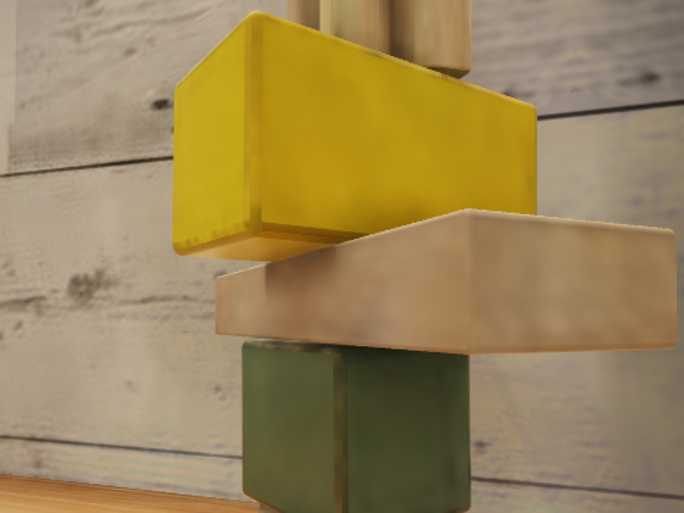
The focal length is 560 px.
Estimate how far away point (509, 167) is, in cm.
9.7
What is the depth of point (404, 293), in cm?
6.1
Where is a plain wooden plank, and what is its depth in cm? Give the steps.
Position in the image: (551, 308)
Edge pixels: (446, 214), (446, 351)
Apparent size = 351 - 214 = 137 px
Real size ~ 1.4 cm
Depth = focal length * real size / apparent size = 560 * 1.4 / 137 = 5.7 cm
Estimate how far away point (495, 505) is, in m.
0.17
